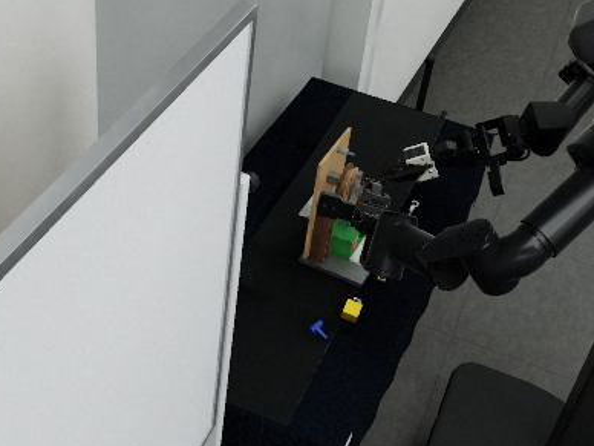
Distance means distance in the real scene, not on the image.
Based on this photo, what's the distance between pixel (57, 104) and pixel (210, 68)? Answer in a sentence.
The real-world distance between pixel (57, 104) and pixel (210, 68) is approximately 0.4 m.
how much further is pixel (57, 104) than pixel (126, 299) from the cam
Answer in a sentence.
The difference in camera distance, pixel (57, 104) minus pixel (126, 299), is 0.4 m.
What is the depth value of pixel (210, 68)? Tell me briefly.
Judging by eye, pixel (210, 68) is 1.1 m from the camera.
